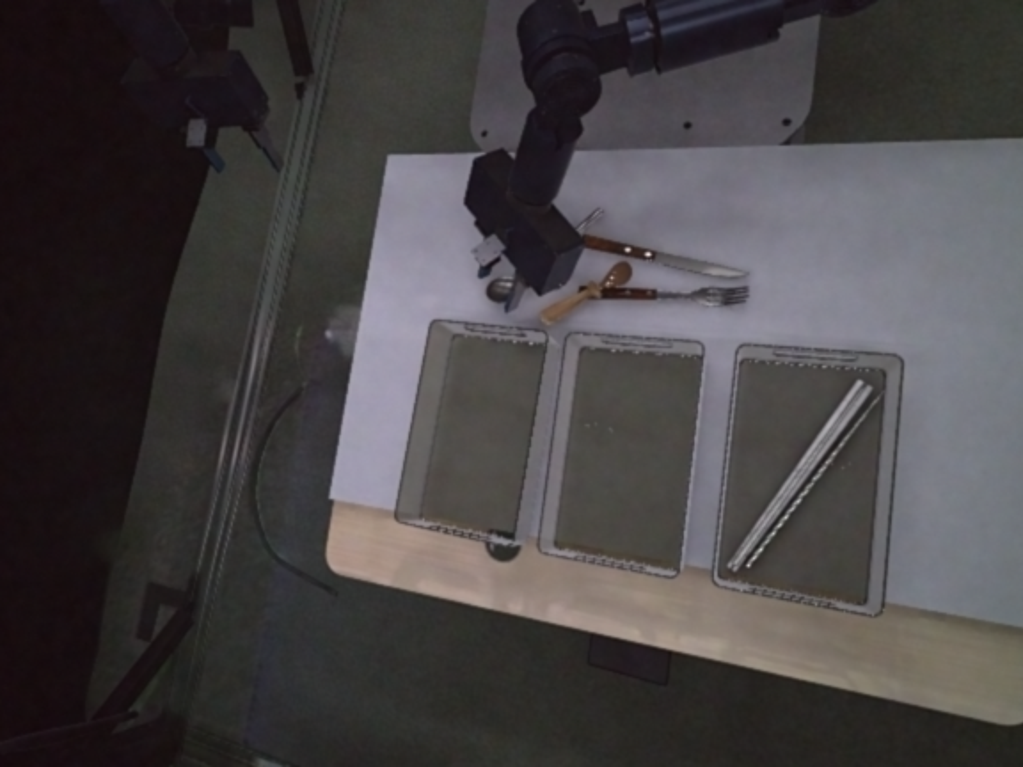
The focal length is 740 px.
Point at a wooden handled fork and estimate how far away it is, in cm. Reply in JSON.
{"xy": [629, 293], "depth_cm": 91.0}
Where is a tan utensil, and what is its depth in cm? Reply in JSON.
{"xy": [615, 277], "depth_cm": 91.3}
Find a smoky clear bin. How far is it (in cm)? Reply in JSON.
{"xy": [768, 442], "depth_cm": 82.9}
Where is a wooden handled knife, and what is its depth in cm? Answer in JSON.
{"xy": [645, 256], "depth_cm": 91.0}
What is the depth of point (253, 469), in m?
1.804
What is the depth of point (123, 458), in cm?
187.6
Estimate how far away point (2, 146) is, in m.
1.515
